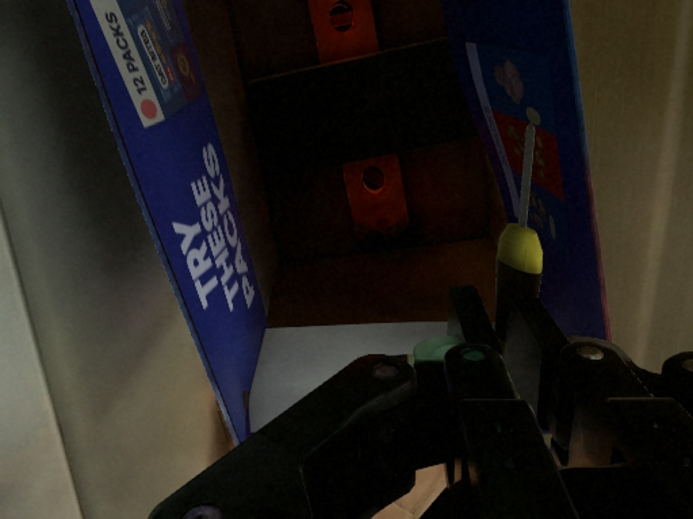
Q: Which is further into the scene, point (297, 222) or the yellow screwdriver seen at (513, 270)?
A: Point (297, 222).
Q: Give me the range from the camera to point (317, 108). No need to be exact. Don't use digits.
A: Forty centimetres.
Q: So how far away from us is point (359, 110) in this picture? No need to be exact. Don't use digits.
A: Forty centimetres.
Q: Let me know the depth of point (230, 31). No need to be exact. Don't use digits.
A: Forty-one centimetres.
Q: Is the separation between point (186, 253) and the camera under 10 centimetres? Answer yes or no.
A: No.
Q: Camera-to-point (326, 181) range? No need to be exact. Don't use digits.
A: Forty-five centimetres.
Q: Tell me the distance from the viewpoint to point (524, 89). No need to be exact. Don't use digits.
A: Twenty-three centimetres.
